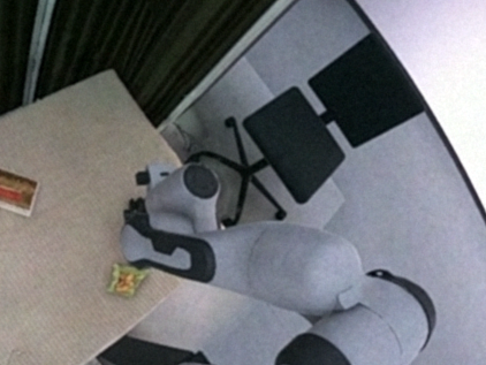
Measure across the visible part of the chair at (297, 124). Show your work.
Real span ≈ 43.4 cm
Edge pixels: (278, 95), (331, 175)
Apparent span = √((331 - 278)² + (175 - 95)²) = 96 px
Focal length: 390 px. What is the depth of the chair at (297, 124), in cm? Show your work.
Distance = focal length × real span / apparent span = 390 × 43.4 / 96 = 176.3 cm
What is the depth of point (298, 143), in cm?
163.2
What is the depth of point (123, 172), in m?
0.986
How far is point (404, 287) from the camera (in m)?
0.380
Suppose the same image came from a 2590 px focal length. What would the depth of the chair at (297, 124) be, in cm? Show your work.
Distance = focal length × real span / apparent span = 2590 × 43.4 / 96 = 1170.9 cm
